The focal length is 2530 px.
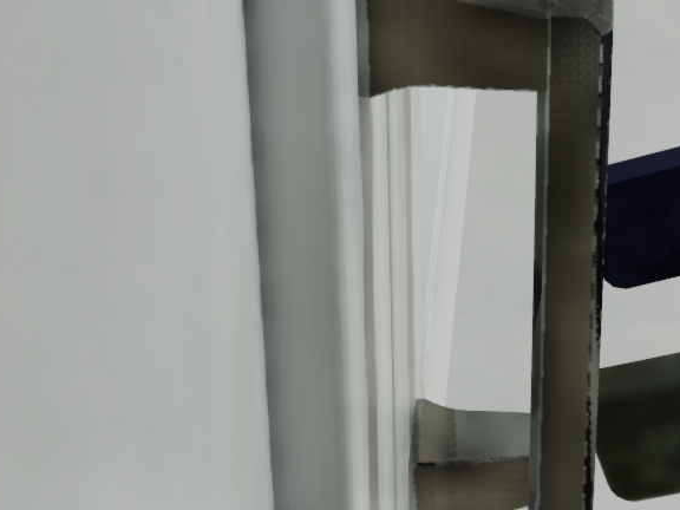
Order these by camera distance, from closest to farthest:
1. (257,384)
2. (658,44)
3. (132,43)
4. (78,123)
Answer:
(78,123) < (132,43) < (257,384) < (658,44)

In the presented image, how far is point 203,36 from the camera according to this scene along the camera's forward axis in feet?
0.809

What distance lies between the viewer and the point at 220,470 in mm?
270

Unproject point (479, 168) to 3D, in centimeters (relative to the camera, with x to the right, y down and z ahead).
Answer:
(8.3, -5.2, 150.4)

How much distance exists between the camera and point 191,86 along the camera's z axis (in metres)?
0.240

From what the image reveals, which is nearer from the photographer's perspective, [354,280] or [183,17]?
[183,17]

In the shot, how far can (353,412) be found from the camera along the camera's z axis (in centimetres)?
31.5

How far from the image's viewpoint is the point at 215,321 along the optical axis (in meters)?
0.262

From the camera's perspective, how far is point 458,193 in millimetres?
559

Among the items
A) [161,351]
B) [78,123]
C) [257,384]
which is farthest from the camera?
[257,384]

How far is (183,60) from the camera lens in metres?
0.235

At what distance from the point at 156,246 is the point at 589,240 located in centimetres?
10.6

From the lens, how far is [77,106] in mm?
187

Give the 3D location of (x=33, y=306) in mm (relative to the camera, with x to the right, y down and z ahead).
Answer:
(-21, 4, 174)

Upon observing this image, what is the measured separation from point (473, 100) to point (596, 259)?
300mm

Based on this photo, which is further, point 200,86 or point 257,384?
point 257,384

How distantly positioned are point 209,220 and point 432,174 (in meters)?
0.255

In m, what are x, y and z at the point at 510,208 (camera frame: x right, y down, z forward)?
(0.099, -0.027, 1.472)

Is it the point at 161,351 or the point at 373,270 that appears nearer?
the point at 161,351

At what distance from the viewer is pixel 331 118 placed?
28.3cm

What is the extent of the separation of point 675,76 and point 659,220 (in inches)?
46.10

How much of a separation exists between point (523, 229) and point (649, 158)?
1.040 m

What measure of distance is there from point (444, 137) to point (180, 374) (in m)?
0.282
